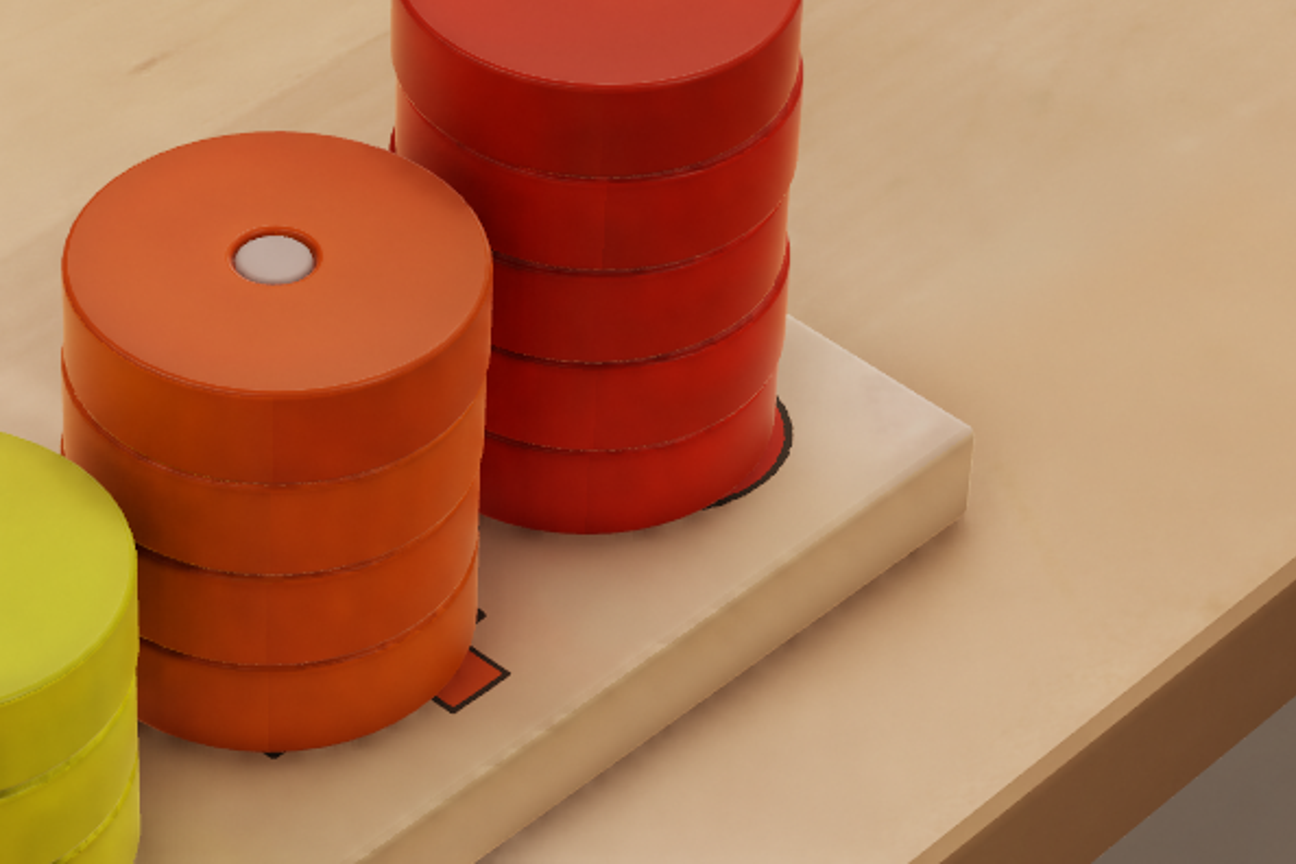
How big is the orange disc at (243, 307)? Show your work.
Physical span: about 3.6 cm
Opposite edges: (63, 307), (490, 307)
Span in the image = 490 - 63 = 427 px
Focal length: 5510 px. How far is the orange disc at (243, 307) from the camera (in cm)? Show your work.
Distance = focal length * physical span / span in the image = 5510 * 3.6 / 427 = 46.5 cm
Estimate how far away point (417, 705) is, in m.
0.490
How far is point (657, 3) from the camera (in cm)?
48.9
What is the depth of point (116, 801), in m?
0.464
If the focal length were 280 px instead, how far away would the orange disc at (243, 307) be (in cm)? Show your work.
Distance = focal length * physical span / span in the image = 280 * 3.6 / 427 = 2.4 cm
